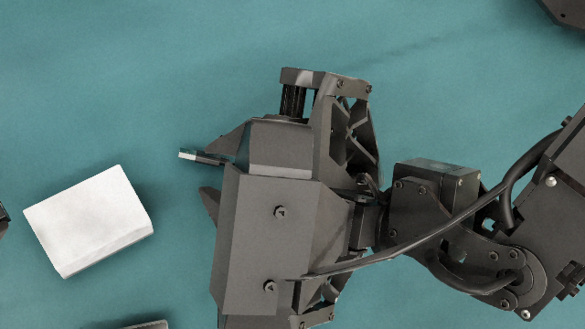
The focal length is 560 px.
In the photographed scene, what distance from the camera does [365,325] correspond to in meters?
0.390

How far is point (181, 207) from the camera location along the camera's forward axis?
1.328ft

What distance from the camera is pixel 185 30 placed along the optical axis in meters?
0.465

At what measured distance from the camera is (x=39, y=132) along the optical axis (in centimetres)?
41.2

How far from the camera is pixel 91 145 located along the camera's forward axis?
41.4 cm

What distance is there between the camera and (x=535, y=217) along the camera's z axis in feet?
0.765

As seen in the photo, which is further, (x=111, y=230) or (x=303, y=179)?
(x=111, y=230)

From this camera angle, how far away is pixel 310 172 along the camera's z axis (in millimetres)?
223

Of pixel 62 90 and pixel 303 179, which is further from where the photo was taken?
pixel 62 90

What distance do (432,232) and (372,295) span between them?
0.177m

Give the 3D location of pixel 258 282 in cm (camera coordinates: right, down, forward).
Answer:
(-1.3, 4.6, 21.9)

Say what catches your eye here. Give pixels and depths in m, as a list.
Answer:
- black usb plug (202, 159): 0.406 m
- white carton (97, 218): 0.360 m

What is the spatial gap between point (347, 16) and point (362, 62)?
0.156 feet

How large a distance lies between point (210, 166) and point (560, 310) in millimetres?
279

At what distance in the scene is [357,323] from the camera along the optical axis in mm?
390

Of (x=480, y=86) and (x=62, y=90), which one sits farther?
(x=480, y=86)

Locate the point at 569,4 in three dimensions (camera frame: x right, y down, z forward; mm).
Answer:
(237, -138, 484)
